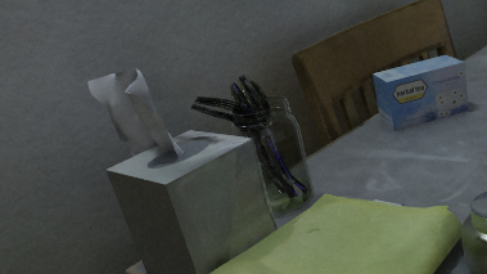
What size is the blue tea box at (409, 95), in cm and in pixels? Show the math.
Actual size ~ 14.1 cm
Endpoints: (377, 104), (466, 80)
Size in pixels = sqrt((466 - 377)**2 + (104 - 80)**2) = 92 px
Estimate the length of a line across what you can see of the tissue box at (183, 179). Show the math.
Actual size ~ 15.1 cm
Endpoints: (117, 198), (258, 160)
Size in pixels = sqrt((258 - 117)**2 + (198 - 160)**2) = 146 px
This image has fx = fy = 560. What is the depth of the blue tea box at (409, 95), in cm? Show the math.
Distance from the camera = focal length * actual size / size in pixels = 560 * 14.1 / 92 = 85.8 cm
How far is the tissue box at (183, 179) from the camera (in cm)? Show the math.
Distance from the camera = focal length * actual size / size in pixels = 560 * 15.1 / 146 = 57.9 cm
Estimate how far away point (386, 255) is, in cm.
51.0
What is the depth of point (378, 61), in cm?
105.7
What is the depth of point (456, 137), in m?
0.81
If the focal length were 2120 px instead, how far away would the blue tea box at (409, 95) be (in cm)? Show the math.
Distance from the camera = focal length * actual size / size in pixels = 2120 * 14.1 / 92 = 324.9 cm
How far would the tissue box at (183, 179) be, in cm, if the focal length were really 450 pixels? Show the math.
Distance from the camera = focal length * actual size / size in pixels = 450 * 15.1 / 146 = 46.5 cm
